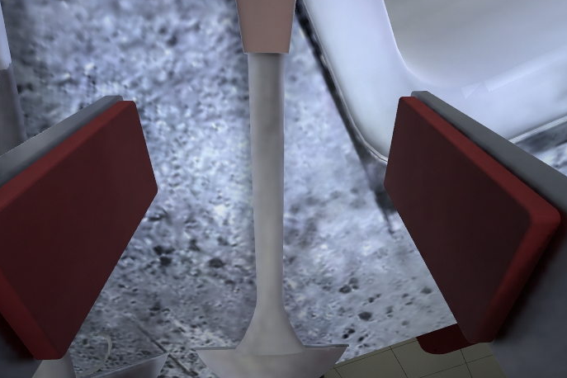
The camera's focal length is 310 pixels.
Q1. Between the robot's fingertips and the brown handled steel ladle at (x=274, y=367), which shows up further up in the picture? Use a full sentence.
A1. In the picture, the robot's fingertips appear further up.

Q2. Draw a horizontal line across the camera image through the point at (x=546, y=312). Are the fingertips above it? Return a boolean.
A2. True.

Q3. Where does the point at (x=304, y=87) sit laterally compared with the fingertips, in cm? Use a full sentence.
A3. Taken left-right from the claw, the point at (x=304, y=87) is located 1.4cm to the right.

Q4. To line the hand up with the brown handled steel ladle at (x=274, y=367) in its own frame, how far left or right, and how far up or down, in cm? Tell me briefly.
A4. Move 0.2cm to the left and 12.4cm down.

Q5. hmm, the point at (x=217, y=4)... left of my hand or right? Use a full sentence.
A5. In this image, the point at (x=217, y=4) sits on the gripper's left.

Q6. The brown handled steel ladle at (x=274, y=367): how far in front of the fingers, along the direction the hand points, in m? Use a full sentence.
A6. Measured along the approach axis, the fingertips are short of the brown handled steel ladle at (x=274, y=367) by 0.015m.

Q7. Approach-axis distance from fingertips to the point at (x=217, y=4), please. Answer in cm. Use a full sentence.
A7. For the fingertips to be even with the point at (x=217, y=4), the arm must advance 7.9cm.

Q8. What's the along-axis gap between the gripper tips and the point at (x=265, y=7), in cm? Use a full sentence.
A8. Measured along the approach axis, the fingertips are short of the point at (x=265, y=7) by 5.3cm.

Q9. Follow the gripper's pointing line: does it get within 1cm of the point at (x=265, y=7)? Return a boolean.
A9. False

